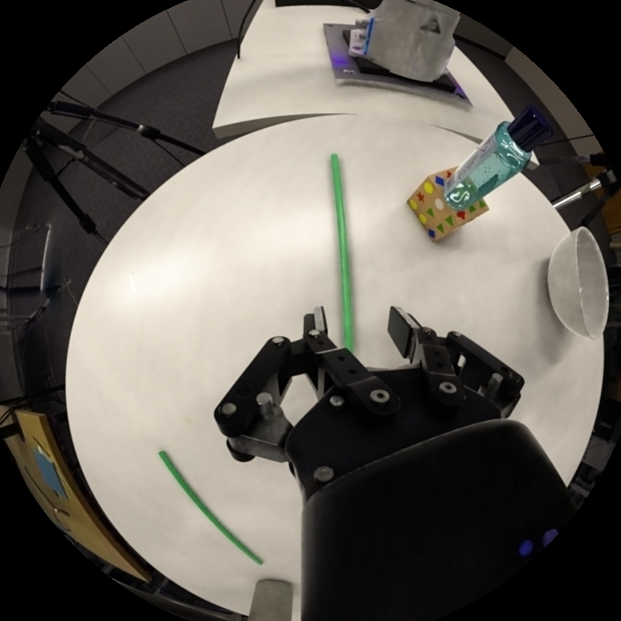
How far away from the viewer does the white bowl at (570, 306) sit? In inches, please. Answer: 5.9
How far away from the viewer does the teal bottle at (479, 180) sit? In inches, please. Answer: 4.4
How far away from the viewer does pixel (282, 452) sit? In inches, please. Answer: 2.6
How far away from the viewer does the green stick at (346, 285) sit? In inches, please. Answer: 8.1
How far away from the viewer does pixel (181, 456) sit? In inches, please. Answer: 8.2
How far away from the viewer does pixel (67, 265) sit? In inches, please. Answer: 38.1
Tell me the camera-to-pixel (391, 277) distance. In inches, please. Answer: 8.4
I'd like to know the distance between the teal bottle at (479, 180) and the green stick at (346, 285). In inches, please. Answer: 5.7
